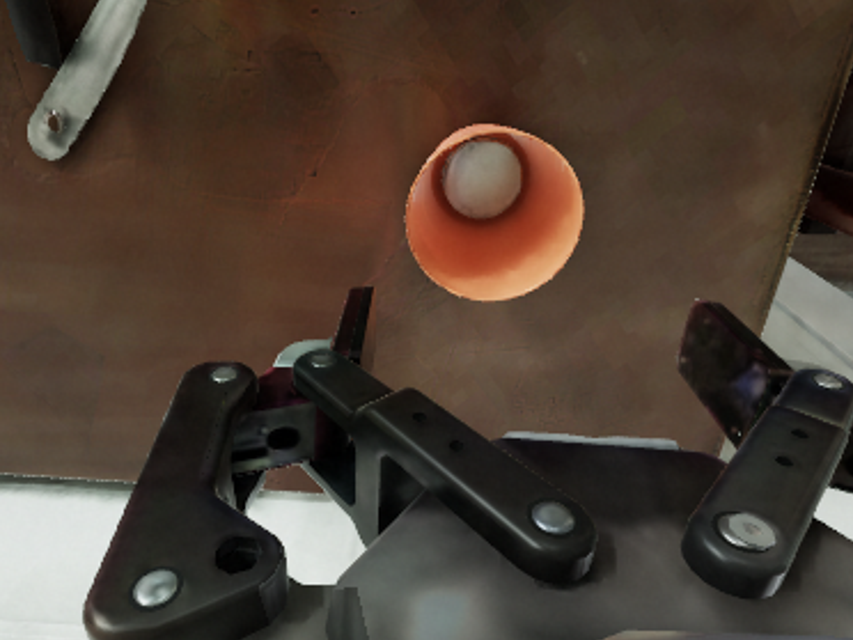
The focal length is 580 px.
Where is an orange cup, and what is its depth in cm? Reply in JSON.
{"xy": [439, 230], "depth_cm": 30.6}
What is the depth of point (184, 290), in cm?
36.9
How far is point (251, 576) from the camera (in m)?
0.072
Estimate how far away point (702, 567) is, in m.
0.075
